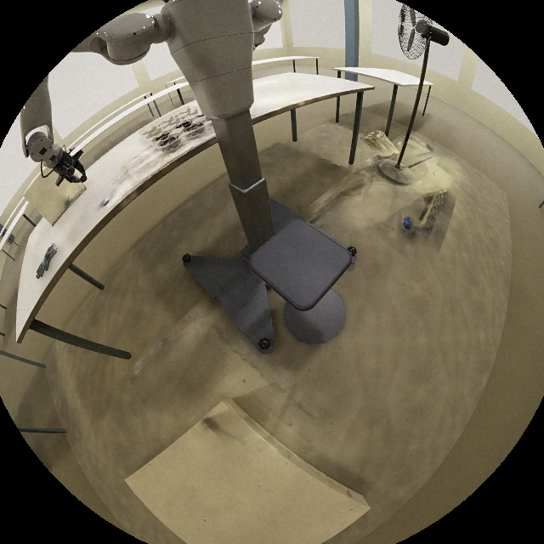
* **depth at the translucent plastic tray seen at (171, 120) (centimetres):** 82.1
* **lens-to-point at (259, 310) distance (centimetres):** 110.9
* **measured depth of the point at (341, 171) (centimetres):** 168.9
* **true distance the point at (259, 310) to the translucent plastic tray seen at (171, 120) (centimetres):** 118.9
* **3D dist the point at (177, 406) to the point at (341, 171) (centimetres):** 223.2
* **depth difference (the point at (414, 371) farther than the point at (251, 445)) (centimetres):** 17.6
